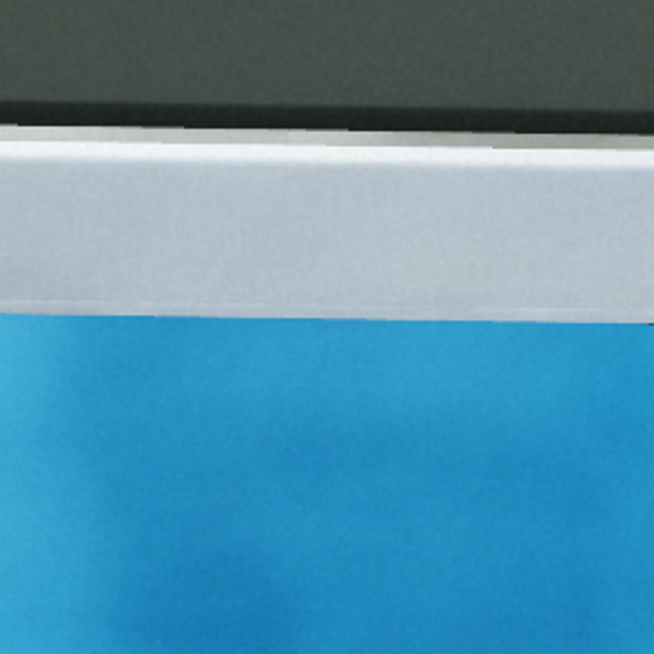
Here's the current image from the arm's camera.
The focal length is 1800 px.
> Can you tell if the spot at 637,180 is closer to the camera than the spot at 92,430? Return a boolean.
True
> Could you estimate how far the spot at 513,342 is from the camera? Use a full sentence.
The distance from the camera to the spot at 513,342 is 9.2 in.
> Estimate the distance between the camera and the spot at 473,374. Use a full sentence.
The camera sees the spot at 473,374 at a depth of 9.0 in.
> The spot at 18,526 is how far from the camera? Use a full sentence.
The spot at 18,526 lies at roughly 8.4 in from the camera.
